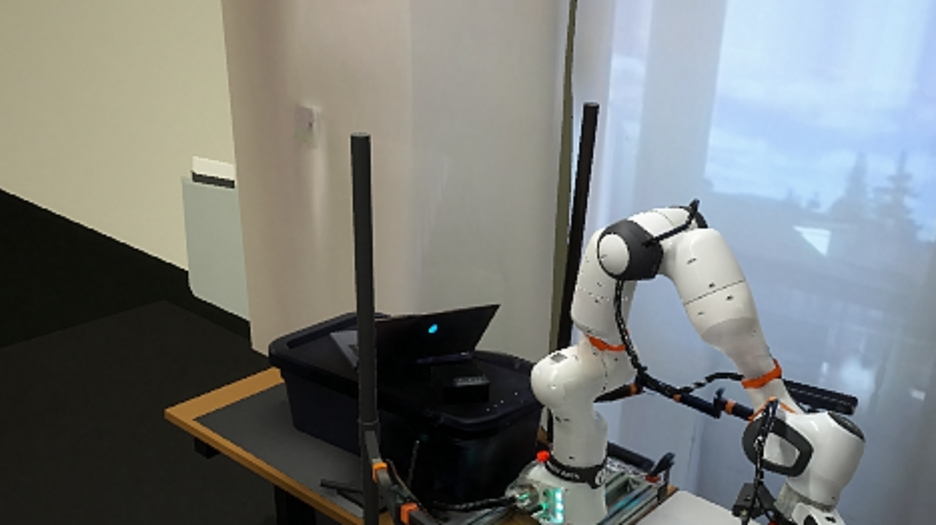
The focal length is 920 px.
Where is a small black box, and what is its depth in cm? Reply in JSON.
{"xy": [463, 381], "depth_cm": 207.3}
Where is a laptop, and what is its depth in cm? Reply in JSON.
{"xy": [393, 331], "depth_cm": 207.6}
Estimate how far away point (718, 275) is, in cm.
148.4
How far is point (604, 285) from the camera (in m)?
1.672
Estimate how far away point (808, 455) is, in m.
1.457
